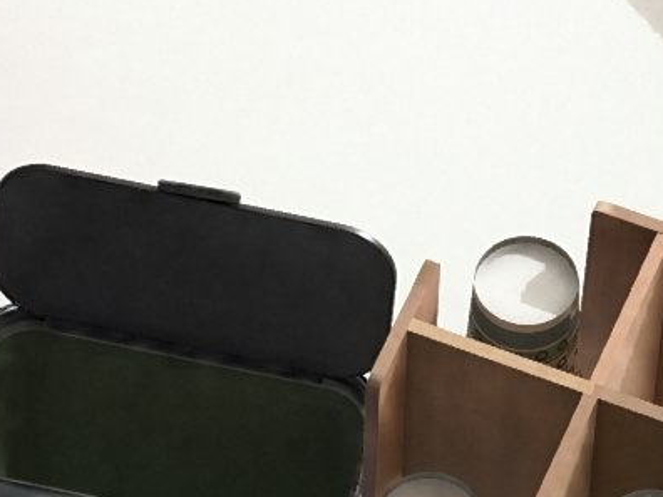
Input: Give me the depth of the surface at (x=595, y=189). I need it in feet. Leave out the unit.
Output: 12.1
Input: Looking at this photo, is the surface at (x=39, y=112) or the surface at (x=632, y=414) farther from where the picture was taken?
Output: surface at (x=39, y=112)
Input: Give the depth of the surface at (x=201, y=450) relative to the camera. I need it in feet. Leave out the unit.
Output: 11.4
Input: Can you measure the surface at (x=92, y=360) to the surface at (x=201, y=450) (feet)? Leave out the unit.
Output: 0.3
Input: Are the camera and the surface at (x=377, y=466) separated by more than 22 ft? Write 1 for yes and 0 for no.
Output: 0
